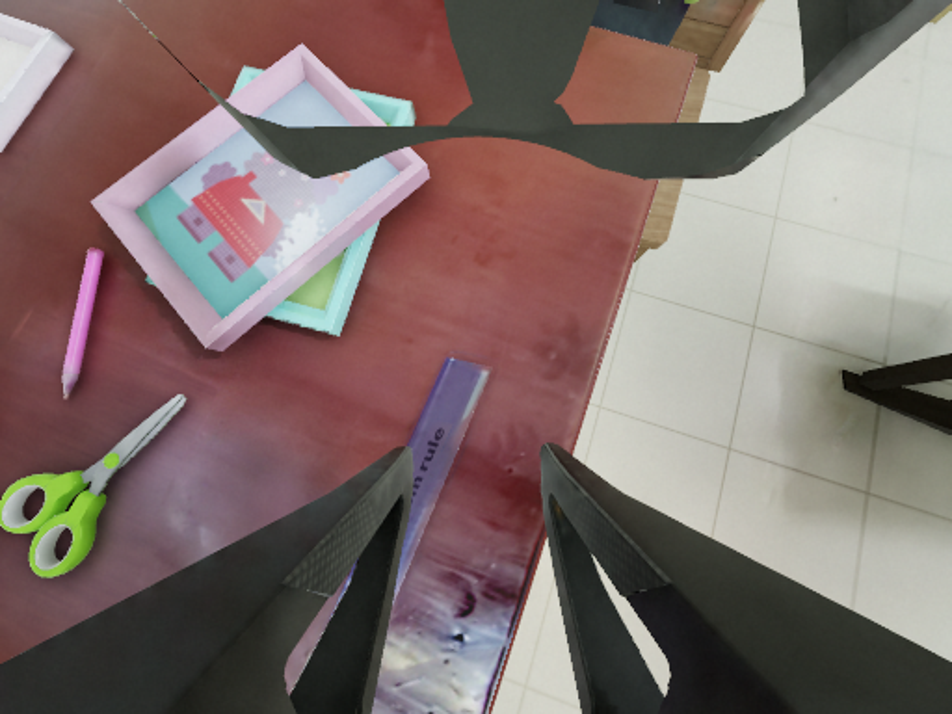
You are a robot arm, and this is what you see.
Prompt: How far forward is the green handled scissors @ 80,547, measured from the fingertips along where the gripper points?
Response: 53mm

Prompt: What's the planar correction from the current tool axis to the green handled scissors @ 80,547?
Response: left: 246mm and down: 113mm

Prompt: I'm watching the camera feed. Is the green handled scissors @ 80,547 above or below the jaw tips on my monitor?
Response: below

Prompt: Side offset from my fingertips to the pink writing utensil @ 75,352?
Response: left: 278mm

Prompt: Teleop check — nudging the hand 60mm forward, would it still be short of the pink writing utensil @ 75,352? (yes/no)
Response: yes

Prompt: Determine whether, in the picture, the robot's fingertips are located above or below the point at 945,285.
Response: below

